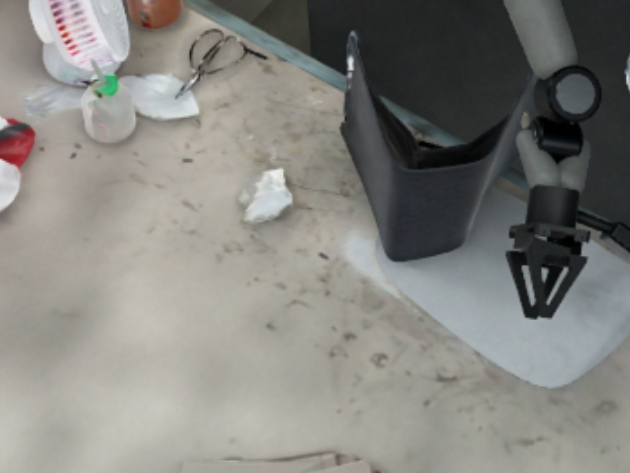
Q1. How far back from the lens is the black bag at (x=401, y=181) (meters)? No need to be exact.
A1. 4.0 metres from the camera.

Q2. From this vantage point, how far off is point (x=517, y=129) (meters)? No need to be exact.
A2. Looks like 4.2 metres.

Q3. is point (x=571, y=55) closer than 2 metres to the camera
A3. nope

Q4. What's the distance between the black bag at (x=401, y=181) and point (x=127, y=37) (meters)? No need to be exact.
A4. I'd say 0.5 metres.

